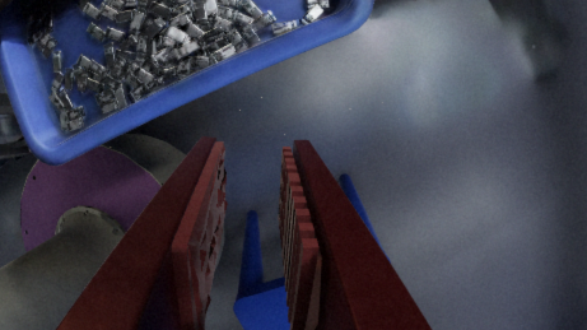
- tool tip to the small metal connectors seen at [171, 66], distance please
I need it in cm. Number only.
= 15.2
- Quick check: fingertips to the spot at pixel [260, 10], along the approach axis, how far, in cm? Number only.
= 14.0
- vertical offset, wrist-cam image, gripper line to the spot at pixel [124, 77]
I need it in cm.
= 1.4 up
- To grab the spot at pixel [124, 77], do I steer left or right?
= left
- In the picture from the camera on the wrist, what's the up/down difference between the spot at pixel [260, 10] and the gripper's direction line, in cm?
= 5.7 up
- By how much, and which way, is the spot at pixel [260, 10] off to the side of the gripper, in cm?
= 0.2 to the right
